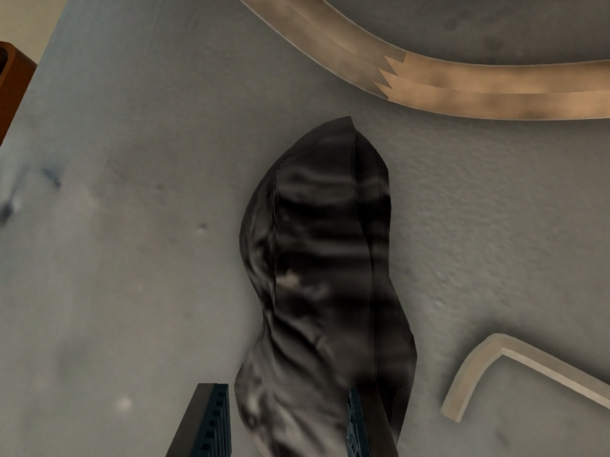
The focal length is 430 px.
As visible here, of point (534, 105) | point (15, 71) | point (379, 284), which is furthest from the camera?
point (15, 71)

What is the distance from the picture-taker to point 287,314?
14.2cm

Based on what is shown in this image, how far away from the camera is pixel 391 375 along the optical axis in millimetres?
133

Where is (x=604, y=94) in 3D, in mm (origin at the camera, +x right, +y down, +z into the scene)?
(103, -46, 149)

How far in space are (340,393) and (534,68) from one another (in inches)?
5.29

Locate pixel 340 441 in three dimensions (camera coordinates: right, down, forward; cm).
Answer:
(1.1, 6.8, 13.8)

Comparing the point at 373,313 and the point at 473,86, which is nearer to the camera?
the point at 373,313

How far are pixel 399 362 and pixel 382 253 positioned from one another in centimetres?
3.4

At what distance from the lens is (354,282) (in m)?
0.135

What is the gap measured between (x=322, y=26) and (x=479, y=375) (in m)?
0.139

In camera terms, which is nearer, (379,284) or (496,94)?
(379,284)

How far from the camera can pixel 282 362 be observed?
14.5 centimetres

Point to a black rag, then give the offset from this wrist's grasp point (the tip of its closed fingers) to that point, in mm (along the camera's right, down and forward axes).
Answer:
(330, 293), offset (13, -37, 5)

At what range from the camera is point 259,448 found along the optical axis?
160mm

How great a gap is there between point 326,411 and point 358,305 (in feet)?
0.118

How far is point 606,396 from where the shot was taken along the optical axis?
14.0cm

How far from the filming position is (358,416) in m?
0.114

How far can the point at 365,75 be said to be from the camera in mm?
171
